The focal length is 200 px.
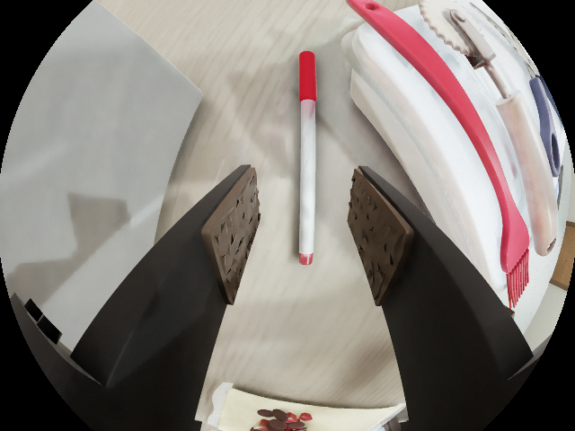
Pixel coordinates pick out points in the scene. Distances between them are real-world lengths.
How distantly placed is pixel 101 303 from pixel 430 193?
0.712 ft

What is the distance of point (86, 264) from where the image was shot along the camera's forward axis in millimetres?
64

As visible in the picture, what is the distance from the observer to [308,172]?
116mm

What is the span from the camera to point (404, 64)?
0.060 meters

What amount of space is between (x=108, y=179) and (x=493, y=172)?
0.182 metres

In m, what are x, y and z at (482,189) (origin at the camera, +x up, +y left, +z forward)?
(0.012, -0.093, 0.063)

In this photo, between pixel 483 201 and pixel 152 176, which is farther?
pixel 152 176

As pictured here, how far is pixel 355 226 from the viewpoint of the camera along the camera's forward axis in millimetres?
70

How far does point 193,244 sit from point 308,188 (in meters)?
0.091

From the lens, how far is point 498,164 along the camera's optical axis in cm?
5.4

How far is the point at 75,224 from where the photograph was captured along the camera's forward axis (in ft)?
0.174

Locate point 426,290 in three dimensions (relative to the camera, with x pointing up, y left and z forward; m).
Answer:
(-0.013, -0.025, 0.028)

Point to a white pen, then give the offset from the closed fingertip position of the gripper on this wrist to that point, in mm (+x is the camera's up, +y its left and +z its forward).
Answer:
(309, 202), offset (0, -6, 38)

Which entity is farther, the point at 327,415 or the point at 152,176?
the point at 327,415

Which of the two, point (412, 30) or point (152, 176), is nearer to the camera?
point (412, 30)

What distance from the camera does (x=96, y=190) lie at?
62 mm

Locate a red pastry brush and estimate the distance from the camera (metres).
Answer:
(398,39), 0.051 metres

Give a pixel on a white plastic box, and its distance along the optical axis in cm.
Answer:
(412,151), 9.0 cm

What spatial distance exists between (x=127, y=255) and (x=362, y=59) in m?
0.170

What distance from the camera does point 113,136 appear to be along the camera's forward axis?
6.1cm
